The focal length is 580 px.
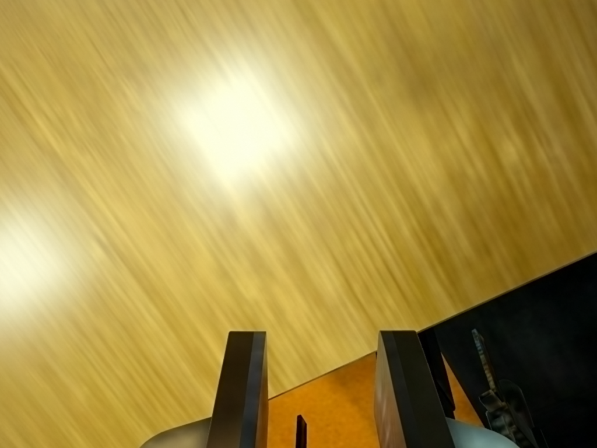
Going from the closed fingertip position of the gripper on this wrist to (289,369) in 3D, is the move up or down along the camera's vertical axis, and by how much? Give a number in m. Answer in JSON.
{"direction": "down", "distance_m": 0.058}

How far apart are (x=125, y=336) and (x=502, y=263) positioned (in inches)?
8.96

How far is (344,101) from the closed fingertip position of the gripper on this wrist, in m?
0.203

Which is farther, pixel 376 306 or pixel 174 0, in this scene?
pixel 376 306

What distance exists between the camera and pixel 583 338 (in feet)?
3.917

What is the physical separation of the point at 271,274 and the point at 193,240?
0.049 meters

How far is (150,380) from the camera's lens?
36.9 centimetres

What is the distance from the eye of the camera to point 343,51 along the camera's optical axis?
0.964ft

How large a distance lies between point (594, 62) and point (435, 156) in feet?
0.286

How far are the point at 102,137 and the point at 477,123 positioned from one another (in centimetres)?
20.0

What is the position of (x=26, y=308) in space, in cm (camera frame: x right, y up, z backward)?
(-16.8, -5.2, -36.1)

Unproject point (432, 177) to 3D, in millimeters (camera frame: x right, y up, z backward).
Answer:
(71, 25, -311)

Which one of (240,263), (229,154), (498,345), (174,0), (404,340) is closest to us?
(404,340)

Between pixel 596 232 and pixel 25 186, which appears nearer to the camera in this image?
pixel 596 232

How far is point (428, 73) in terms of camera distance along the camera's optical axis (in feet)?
0.964

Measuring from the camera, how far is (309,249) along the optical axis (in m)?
0.331

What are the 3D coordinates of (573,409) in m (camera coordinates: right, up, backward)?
(0.587, -0.397, -1.249)

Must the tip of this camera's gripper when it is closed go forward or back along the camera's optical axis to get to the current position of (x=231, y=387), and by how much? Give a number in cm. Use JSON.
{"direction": "back", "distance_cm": 2.3}

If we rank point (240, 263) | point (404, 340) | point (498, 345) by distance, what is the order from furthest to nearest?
point (498, 345) > point (240, 263) > point (404, 340)

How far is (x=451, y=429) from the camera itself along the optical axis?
0.096 m

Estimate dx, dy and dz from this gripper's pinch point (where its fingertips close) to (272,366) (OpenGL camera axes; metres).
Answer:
(-0.021, -0.056, -0.234)

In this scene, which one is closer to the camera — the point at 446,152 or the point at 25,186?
the point at 446,152

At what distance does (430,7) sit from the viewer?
0.930ft

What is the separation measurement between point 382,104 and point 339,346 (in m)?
0.144

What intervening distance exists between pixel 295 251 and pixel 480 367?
1.023m

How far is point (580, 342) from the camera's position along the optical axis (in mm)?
1197

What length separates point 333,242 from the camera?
32.8 cm
